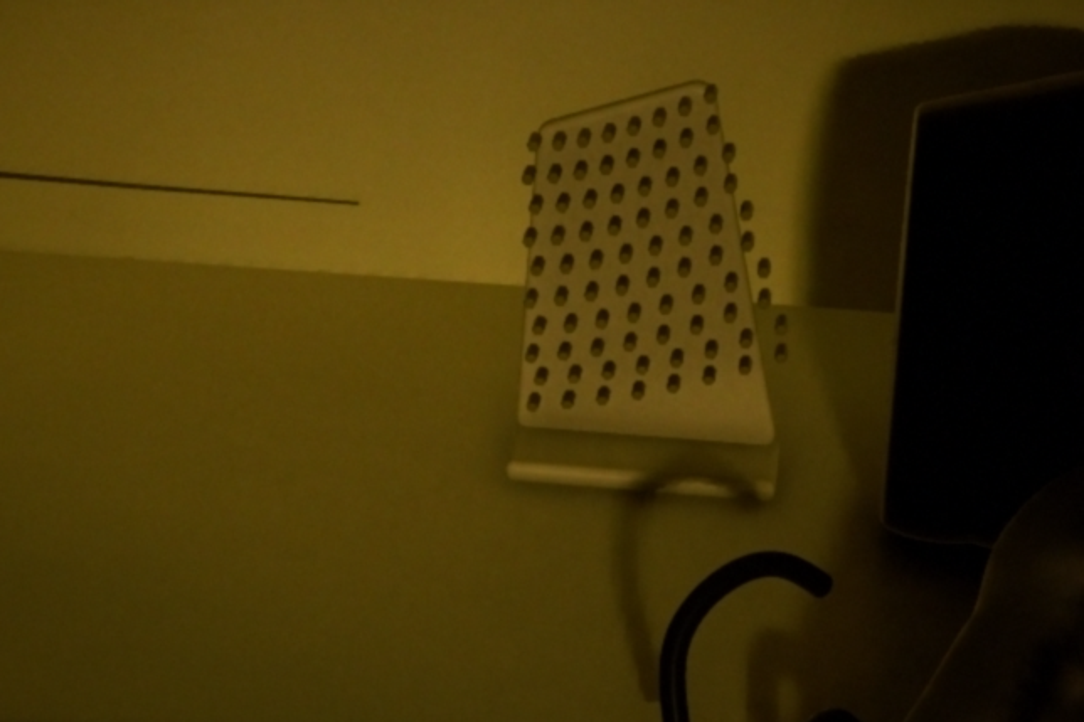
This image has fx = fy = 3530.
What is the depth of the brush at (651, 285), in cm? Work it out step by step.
Real size ≈ 8.4 cm
Edges: (640, 491), (663, 87)
Size in the image = √((663 - 640)² + (491 - 87)²) = 405 px
Distance = focal length × real size / size in the image = 3530 × 8.4 / 405 = 73.2 cm
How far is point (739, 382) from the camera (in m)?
0.750
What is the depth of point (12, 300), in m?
0.833
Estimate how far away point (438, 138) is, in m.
0.842
